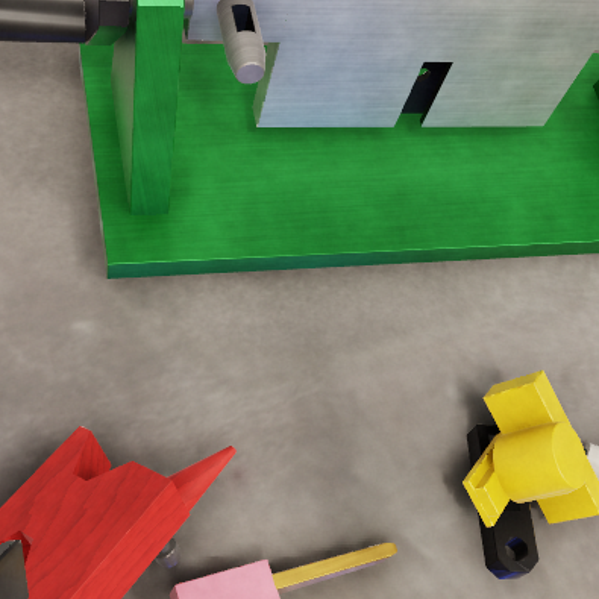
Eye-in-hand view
Question: Need to know if the red anvil-shaped block at (x=96, y=510) is further from the camera than the yellow block at (x=525, y=420).
Answer: No

Question: Compare the depth of the spot at (x=507, y=489) and the stand at (x=460, y=76). Which is farther?
Answer: stand at (x=460, y=76)

Question: Tell me if the spot at (x=396, y=260) is beyond 0.2 m from the camera.
Answer: Yes

Question: How far are the stand at (x=460, y=76) and the spot at (x=135, y=205) from each other (m)? Number only.
Answer: 0.128

Question: What's the range from the camera to the spot at (x=169, y=155) (m)? Number only.
Answer: 0.311

Question: Please tell me the depth of the spot at (x=135, y=205) as seen from the camera. Use m. Number only.
Answer: 0.324

Question: Estimate the camera's range to the spot at (x=435, y=495). Use m. Number only.
Answer: 0.309

